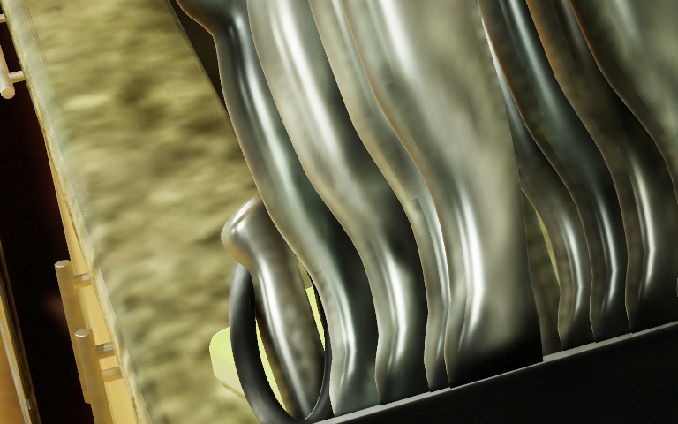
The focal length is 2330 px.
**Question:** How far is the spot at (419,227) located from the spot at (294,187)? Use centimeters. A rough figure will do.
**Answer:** 5 cm.

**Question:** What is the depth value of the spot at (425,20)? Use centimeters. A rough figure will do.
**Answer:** 43 cm.

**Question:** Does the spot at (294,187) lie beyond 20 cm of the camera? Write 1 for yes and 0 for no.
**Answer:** 1

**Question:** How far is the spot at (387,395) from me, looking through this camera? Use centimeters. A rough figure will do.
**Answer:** 49 cm.

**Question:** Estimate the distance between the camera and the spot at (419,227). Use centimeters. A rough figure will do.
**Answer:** 46 cm.

